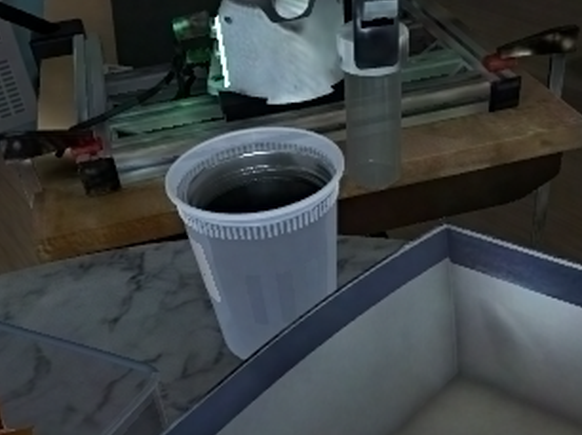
Point (333,48) has a depth from the camera of 85.9cm.
Point (461,352) and point (88,82) differ in depth, and the closer of them is point (461,352).
The distance from point (191,306) to point (88,82) is 51.9cm.
The straight-line distance between point (341,95) and point (234,90) is 12.0cm.
The camera is separated from point (191,327) by 58.1cm.
The depth of point (341,95) is 87.0cm.
Relative to the camera, point (191,306) sits at a depth of 60.3cm.
